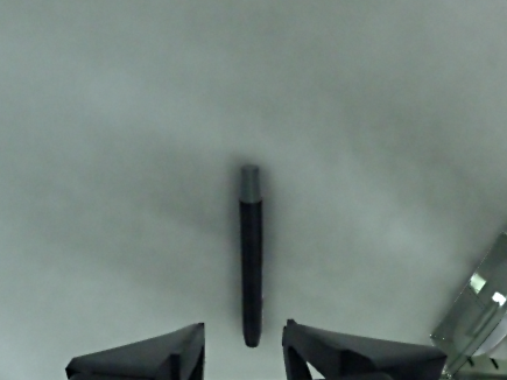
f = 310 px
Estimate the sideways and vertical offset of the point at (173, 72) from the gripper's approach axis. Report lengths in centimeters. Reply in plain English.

You'd move 3.4 centimeters left and 12.1 centimeters up.

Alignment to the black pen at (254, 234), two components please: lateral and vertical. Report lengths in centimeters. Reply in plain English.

Roughly 0.7 centimeters right and 3.7 centimeters up.

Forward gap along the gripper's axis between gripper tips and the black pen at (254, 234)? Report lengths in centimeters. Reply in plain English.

Roughly 3.8 centimeters ahead of the tips.

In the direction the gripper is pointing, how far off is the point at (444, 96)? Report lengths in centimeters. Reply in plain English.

About 3.1 centimeters along the axis.

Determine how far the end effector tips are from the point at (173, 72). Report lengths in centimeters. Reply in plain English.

Distance is 13.0 centimeters.

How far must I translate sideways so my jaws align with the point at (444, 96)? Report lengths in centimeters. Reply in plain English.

Roughly 11.9 centimeters right for the point at (444, 96).

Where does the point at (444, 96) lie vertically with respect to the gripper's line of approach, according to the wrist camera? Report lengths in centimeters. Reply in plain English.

It's 12.1 centimeters up.

